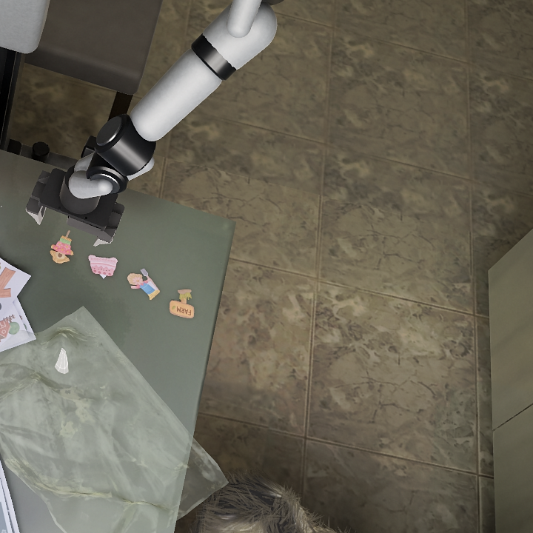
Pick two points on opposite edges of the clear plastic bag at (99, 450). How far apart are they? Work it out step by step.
Physical size: about 35.7 cm
Opposite edges: (6, 340), (165, 528)
Apparent size = sqrt((165 - 6)^2 + (528 - 340)^2) = 246 px
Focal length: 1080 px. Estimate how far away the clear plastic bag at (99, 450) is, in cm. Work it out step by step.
Depth = focal length * physical size / apparent size = 1080 * 35.7 / 246 = 156.7 cm
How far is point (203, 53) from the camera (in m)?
1.344
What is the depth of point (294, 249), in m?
2.740
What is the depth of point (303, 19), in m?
3.127
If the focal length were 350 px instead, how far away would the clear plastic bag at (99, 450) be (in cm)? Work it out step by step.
Depth = focal length * physical size / apparent size = 350 * 35.7 / 246 = 50.8 cm
